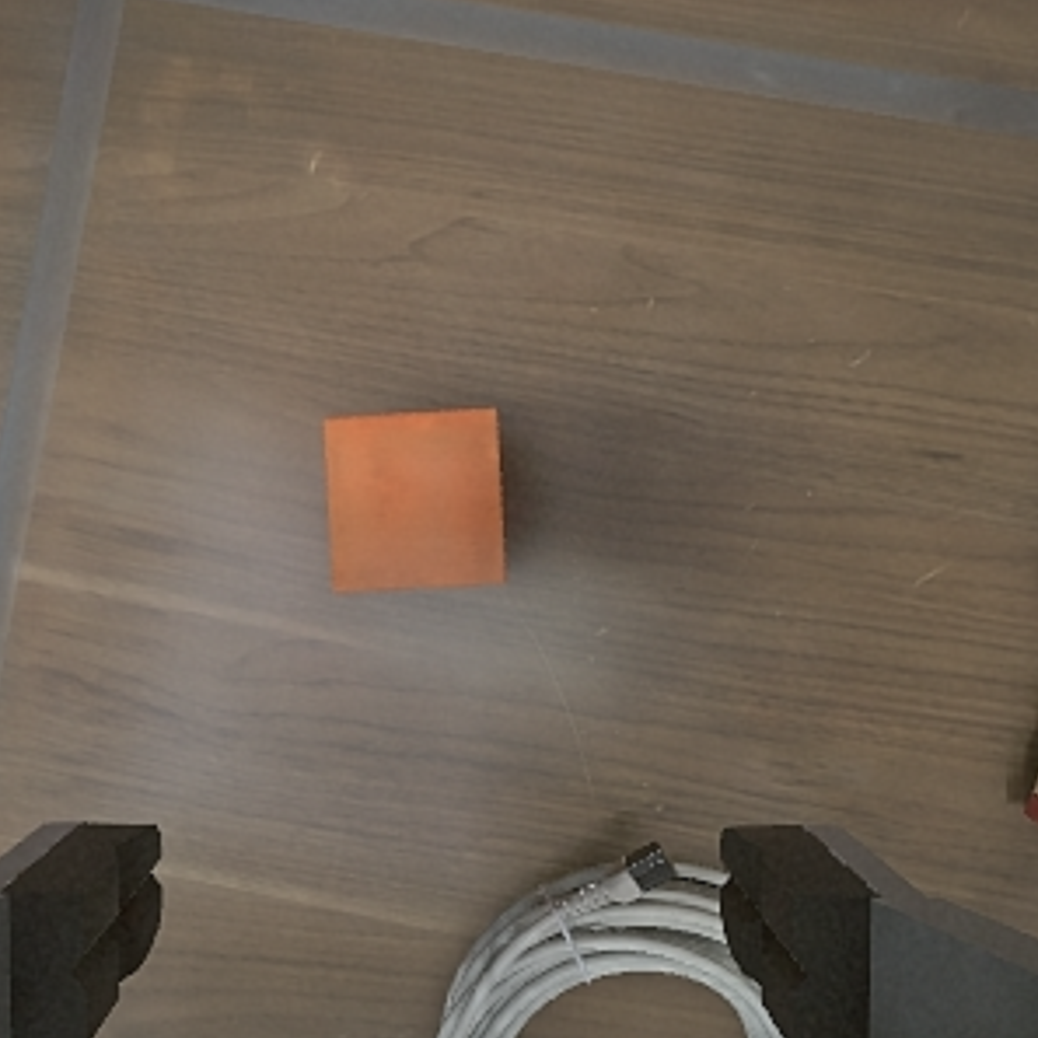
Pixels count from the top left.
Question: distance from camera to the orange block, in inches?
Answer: 7.1

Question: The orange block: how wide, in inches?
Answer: 2.1

